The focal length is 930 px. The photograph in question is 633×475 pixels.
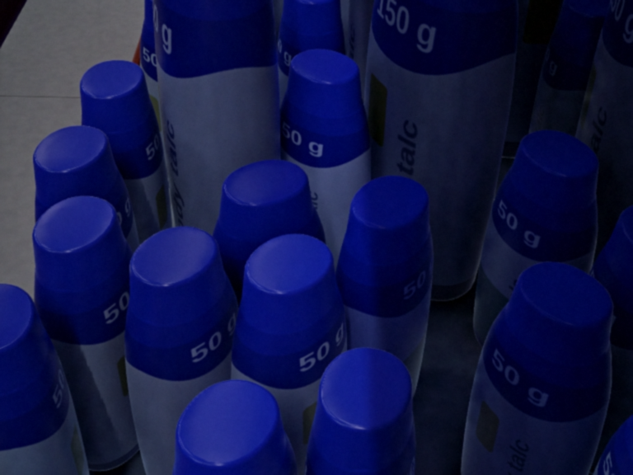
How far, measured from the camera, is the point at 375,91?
0.39 meters

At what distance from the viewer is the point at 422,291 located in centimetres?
33.5

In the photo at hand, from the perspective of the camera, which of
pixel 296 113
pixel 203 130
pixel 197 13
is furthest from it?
pixel 296 113

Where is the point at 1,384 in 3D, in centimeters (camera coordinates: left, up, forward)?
(9.0, -4.2, 26.7)

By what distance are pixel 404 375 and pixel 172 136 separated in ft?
0.54

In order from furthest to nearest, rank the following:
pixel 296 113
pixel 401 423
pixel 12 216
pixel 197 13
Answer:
1. pixel 12 216
2. pixel 296 113
3. pixel 197 13
4. pixel 401 423

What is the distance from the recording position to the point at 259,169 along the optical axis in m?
0.33

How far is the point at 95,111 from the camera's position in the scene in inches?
14.39

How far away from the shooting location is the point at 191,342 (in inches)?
11.66

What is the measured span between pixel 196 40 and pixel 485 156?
0.12 metres

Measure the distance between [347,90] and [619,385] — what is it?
15.4cm

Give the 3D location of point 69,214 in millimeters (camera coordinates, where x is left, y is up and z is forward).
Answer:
(81, 7, 306)

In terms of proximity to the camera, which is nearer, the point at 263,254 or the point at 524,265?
the point at 263,254

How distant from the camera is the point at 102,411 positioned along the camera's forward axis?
0.33m

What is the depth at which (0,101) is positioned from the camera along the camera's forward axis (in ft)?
6.34

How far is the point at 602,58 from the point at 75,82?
1.75 metres

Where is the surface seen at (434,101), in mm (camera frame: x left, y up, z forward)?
(-46, 53, 362)

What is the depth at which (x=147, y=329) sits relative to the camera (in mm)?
292

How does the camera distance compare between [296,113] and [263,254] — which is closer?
[263,254]

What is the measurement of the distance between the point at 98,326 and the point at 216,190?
0.09 metres

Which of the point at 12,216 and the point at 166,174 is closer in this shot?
the point at 166,174

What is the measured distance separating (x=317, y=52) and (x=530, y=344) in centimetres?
16.6

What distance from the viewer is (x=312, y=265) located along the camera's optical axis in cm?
28.9
